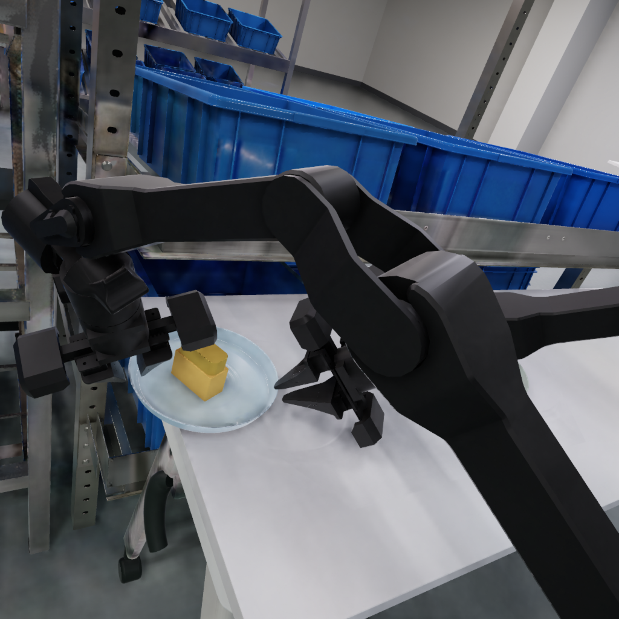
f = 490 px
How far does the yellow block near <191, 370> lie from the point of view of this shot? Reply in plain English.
Estimated at 58.8 cm.
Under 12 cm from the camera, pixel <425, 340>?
nope
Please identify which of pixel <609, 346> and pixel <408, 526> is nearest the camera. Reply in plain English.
Pretty sure it's pixel <408, 526>.
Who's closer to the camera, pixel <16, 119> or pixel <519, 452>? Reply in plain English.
Pixel <519, 452>, I think.
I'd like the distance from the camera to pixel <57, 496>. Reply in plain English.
123.7 cm.
